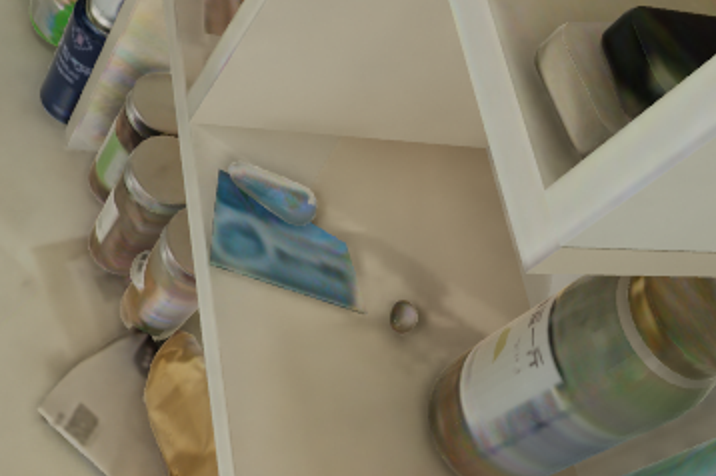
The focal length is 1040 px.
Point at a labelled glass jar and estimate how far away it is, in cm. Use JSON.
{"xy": [593, 387], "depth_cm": 43.7}
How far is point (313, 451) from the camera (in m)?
0.502
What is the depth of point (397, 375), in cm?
54.5
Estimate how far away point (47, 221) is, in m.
0.781
